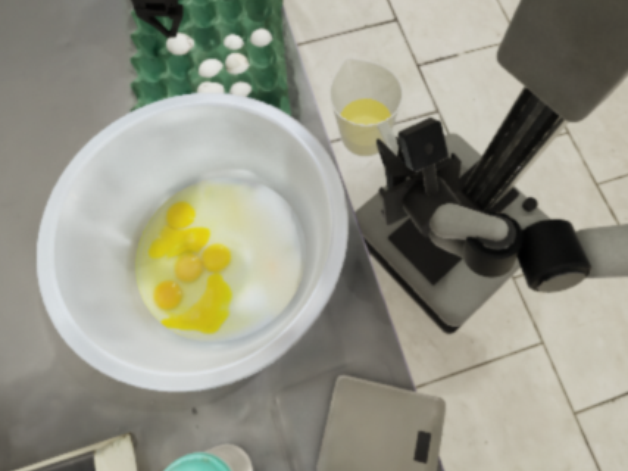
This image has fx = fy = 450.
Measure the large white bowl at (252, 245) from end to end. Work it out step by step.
Physical span: about 39.7 cm
Edges: (38, 242), (346, 242)
Apparent span = 346 - 38 = 308 px
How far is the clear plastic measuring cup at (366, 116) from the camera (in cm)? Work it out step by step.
Physical span: about 12.9 cm
Edges: (366, 60), (366, 156)
Apparent span = 156 - 60 = 96 px
Distance = focal length * physical span / apparent span = 450 * 12.9 / 96 = 60.5 cm
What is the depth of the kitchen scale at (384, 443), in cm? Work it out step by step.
Physical span: about 16.3 cm
Edges: (326, 425), (439, 452)
Apparent span = sqrt((439 - 326)^2 + (452 - 425)^2) = 116 px
Distance = focal length * physical span / apparent span = 450 * 16.3 / 116 = 63.2 cm
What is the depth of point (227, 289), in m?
0.71
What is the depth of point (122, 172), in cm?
67.3
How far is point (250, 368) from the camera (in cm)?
53.2
